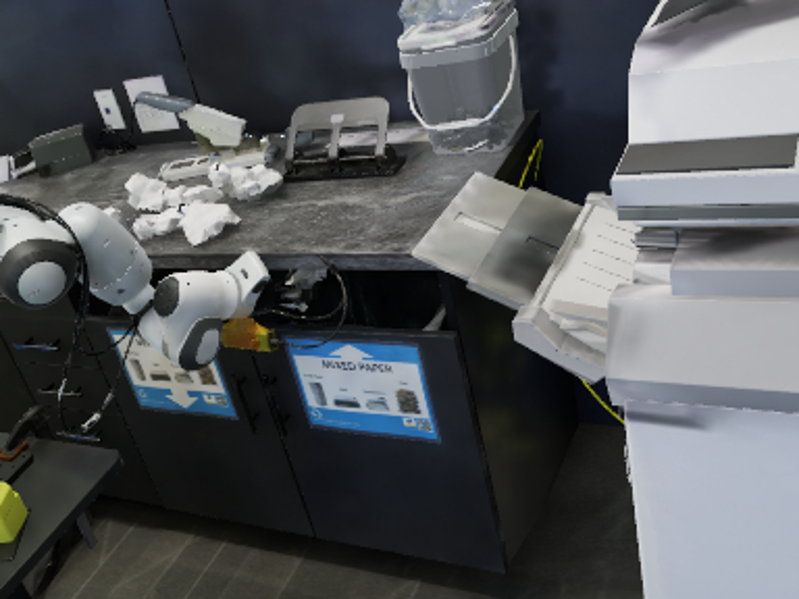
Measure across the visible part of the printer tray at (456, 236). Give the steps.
Physical size ≈ 9.8 cm
Edges: (445, 208), (495, 240)
Size in the image = √((495 − 445)² + (240 − 208)²) = 59 px
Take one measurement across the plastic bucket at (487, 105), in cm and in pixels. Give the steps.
Physical size ≈ 22.8 cm
Edges: (459, 41), (483, 151)
Size in the image = √((483 − 459)² + (151 − 41)²) = 113 px
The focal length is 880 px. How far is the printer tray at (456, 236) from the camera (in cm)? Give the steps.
Distance from the camera = focal length × physical size ÷ size in the image = 880 × 9.8 ÷ 59 = 146.2 cm
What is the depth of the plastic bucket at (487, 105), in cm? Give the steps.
Distance from the camera = focal length × physical size ÷ size in the image = 880 × 22.8 ÷ 113 = 177.6 cm
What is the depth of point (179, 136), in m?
2.407
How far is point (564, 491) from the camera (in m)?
2.099
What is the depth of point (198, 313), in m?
1.519
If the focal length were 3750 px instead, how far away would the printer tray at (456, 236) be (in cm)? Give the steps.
Distance from the camera = focal length × physical size ÷ size in the image = 3750 × 9.8 ÷ 59 = 622.9 cm
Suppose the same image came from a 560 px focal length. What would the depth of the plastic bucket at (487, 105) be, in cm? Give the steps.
Distance from the camera = focal length × physical size ÷ size in the image = 560 × 22.8 ÷ 113 = 113.0 cm
